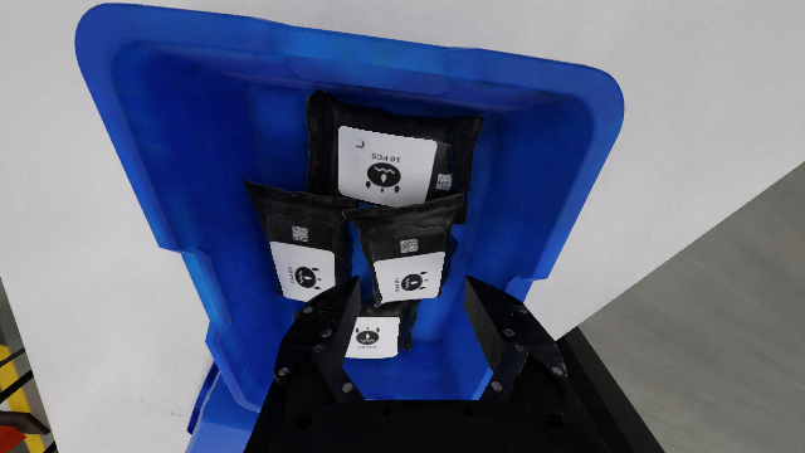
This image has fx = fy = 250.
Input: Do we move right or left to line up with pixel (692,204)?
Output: right
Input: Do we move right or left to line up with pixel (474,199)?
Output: right
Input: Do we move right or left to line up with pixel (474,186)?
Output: right
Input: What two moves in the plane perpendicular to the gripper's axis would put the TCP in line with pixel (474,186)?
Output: right: 0.054 m; up: 0.073 m
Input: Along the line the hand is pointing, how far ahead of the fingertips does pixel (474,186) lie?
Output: 0.031 m
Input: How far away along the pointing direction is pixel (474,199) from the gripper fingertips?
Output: 0.035 m
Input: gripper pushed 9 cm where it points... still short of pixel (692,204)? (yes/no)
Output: no
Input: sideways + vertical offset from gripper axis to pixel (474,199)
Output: right: 0.056 m; up: 0.062 m
